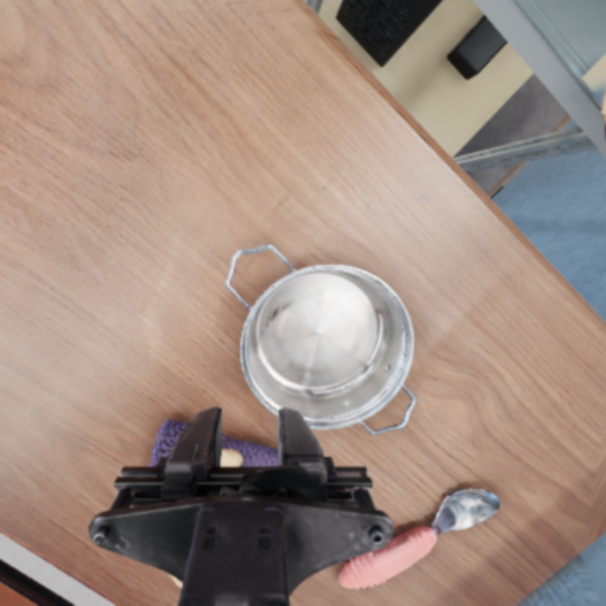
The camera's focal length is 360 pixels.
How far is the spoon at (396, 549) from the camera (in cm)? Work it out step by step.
Physical size ≈ 12.8 cm
Edges: (340, 584), (491, 491)
Size in pixels = √((491 − 340)² + (584 − 491)²) = 177 px
Distance = focal length × physical size / size in pixels = 360 × 12.8 / 177 = 26.0 cm
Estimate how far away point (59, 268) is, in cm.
22.2
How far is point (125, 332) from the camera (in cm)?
23.1
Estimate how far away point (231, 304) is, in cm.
22.9
